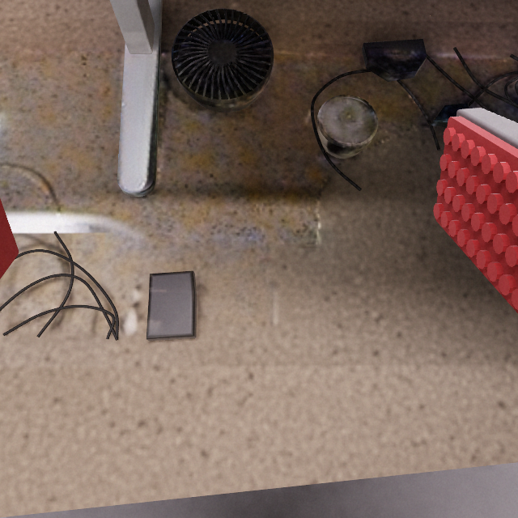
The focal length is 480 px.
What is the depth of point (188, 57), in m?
1.00
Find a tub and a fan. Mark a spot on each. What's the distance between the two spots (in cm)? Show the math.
Tub: pixel (358, 119), depth: about 95.3 cm
Fan: pixel (227, 66), depth: about 96.8 cm
Difference in the image plane: about 28.1 cm
Depth difference = 96.8 - 95.3 = 1.5 cm
Distance = sqrt(difference in the image plane^2 + depth difference^2) = sqrt(28.1^2 + 1.5^2) = 28.1 cm
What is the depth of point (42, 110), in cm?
102.5
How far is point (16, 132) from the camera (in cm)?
100.9
